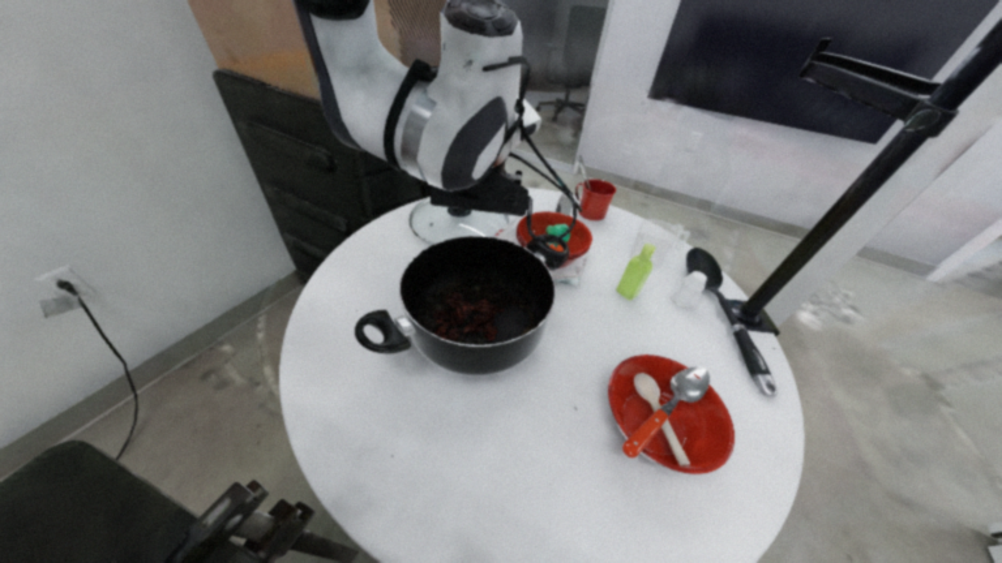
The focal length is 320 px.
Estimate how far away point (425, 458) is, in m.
0.416
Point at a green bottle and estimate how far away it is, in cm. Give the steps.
Pixel: (634, 282)
Edges: (624, 297), (651, 243)
Size in pixels = √((651 - 624)² + (297 - 243)²) = 60 px
True size ≈ 12.1 cm
Distance from the camera = focal length · true size / size in pixels = 320 · 12.1 / 60 = 64.5 cm
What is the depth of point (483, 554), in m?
0.352
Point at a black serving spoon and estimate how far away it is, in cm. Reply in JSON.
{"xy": [744, 340], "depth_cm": 56.4}
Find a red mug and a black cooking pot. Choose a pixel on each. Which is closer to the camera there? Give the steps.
Red mug: at (594, 210), depth ≈ 84.0 cm
Black cooking pot: at (485, 361), depth ≈ 44.9 cm
Depths: 44.9 < 84.0
Closer to the camera: black cooking pot
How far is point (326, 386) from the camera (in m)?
0.476
